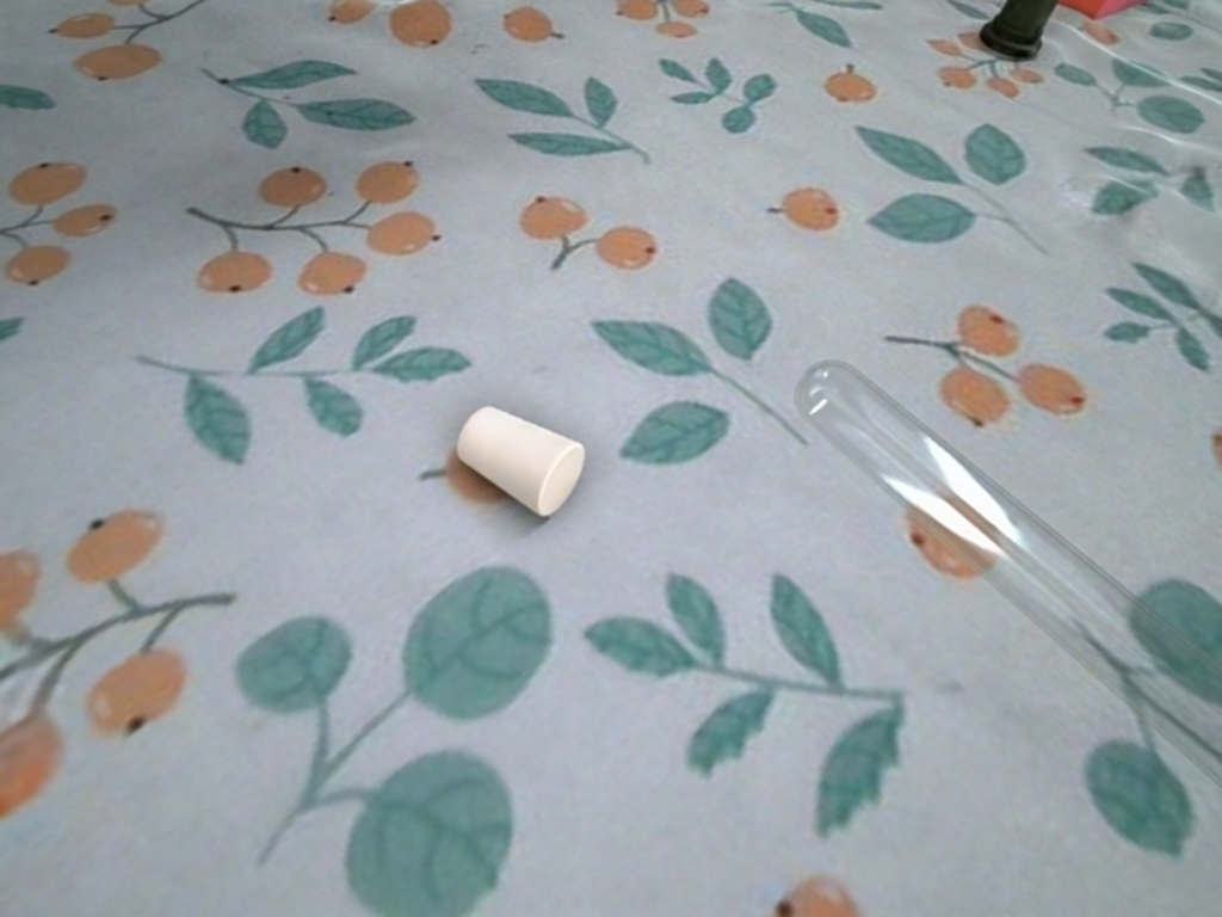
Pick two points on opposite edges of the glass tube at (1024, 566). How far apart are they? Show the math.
Real size: about 1.9 cm
Edge pixels: (1001, 593), (1055, 531)
Size in the image = sqrt((1055 - 1001)^2 + (593 - 531)^2) = 82 px
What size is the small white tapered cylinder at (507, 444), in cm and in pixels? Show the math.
Real size: about 3.1 cm
Edge pixels: (469, 419), (572, 488)
Size in the image = sqrt((572 - 469)^2 + (488 - 419)^2) = 124 px
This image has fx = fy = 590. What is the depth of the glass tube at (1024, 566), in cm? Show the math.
Depth = focal length * real size / size in the image = 590 * 1.9 / 82 = 13.7 cm
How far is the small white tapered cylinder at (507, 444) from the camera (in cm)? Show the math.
Depth = focal length * real size / size in the image = 590 * 3.1 / 124 = 14.8 cm
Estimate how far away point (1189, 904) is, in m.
0.121
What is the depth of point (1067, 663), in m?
0.145
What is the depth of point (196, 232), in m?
0.195
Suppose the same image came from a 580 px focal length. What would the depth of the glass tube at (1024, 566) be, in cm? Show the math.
Depth = focal length * real size / size in the image = 580 * 1.9 / 82 = 13.4 cm
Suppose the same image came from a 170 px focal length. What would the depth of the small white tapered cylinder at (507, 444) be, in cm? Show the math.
Depth = focal length * real size / size in the image = 170 * 3.1 / 124 = 4.2 cm
